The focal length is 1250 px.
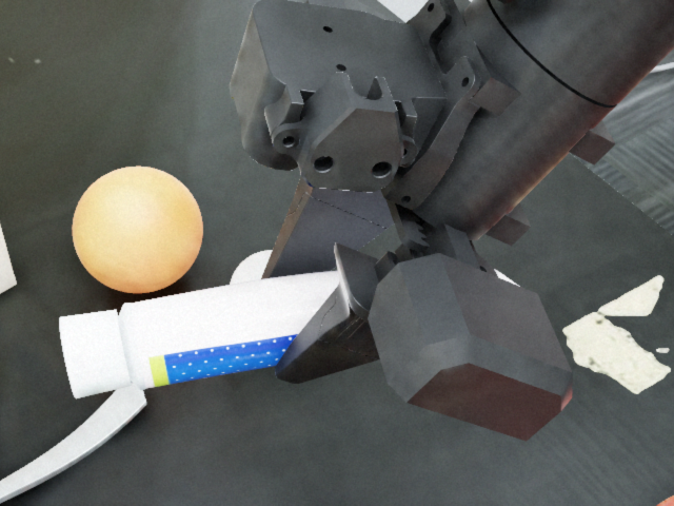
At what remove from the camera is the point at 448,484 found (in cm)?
53.7

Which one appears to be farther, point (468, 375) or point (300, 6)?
point (300, 6)

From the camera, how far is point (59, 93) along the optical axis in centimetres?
72.4

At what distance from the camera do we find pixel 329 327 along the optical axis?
16.90 inches

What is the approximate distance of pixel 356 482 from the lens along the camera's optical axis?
53.8 centimetres

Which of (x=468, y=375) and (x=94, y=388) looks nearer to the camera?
(x=468, y=375)

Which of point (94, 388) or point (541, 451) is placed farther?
point (541, 451)

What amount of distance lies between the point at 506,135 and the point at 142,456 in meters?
0.24

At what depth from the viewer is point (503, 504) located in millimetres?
530

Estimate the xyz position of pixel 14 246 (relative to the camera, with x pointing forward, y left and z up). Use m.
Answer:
(0.639, 0.166, 0.004)

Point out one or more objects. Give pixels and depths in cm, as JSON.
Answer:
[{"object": "orange ball", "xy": [163, 220], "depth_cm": 57.6}, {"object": "toothpaste tube", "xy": [167, 353], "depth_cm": 45.0}]

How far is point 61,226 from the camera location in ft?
2.13

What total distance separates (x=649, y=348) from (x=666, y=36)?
0.24 meters

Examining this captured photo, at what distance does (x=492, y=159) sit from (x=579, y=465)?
200 mm

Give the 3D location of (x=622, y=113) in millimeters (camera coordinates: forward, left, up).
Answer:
(1854, -423, 207)

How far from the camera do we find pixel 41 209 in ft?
2.16

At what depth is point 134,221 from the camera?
0.57m

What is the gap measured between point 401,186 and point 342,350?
3.05 inches
